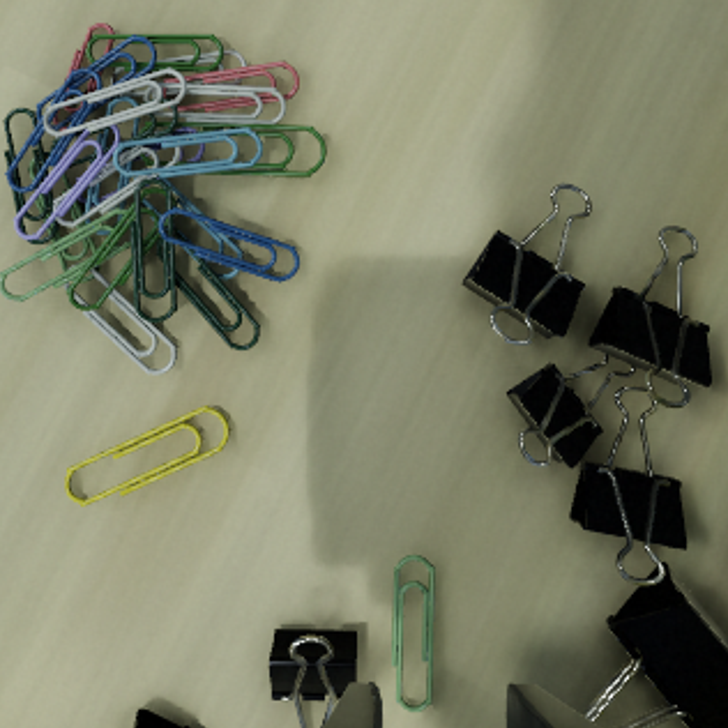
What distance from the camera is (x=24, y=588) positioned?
0.165m

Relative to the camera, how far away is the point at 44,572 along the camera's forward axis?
16.4 centimetres

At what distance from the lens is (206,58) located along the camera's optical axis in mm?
137

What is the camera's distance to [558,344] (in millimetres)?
152

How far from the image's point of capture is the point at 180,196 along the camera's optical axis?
14.2 centimetres

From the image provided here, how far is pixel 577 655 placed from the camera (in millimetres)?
166

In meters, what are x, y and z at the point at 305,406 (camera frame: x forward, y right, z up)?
(0.156, -0.014, -0.005)

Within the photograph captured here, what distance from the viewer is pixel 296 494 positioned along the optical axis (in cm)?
16.0

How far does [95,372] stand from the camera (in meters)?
0.155

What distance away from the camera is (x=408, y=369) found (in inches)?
6.05

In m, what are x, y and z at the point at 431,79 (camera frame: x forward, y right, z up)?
(0.140, 0.017, 0.074)
